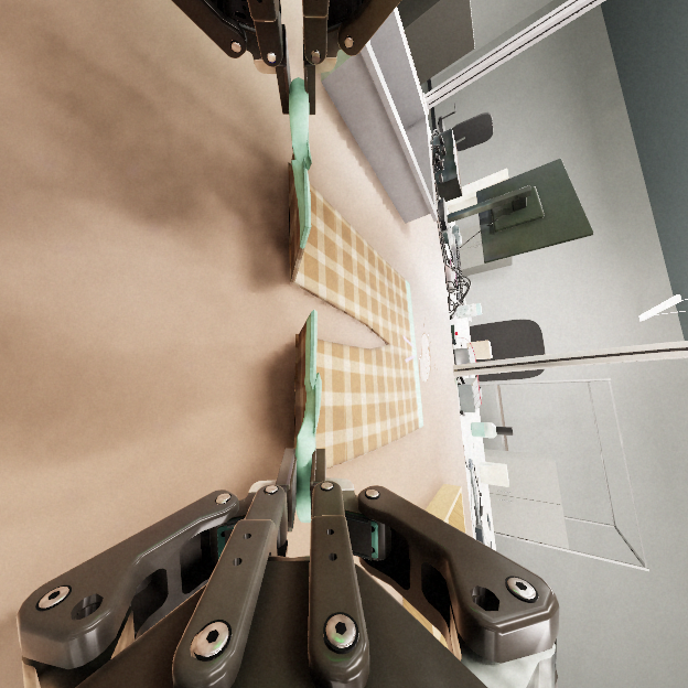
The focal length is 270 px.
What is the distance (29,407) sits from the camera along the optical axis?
9.3cm

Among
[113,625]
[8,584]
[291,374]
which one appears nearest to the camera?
[113,625]

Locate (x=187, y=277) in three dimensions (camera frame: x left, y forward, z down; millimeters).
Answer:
(104, 162, -43)

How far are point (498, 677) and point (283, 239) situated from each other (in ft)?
0.91

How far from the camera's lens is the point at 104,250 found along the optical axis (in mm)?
123

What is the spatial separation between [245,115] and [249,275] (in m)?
0.15

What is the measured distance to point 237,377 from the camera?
0.18 metres

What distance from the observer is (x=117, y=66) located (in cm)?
14.1

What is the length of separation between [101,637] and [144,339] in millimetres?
122

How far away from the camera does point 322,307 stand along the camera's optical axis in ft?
0.98

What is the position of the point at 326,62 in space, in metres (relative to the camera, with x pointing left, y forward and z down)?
(0.014, 0.160, -0.165)

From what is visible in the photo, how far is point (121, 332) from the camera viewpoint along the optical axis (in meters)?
0.12

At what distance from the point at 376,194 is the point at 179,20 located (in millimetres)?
375

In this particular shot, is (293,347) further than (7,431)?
Yes

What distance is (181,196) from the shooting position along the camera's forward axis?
0.541ft

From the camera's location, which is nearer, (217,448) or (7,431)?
(7,431)

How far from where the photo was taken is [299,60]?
32.4 cm
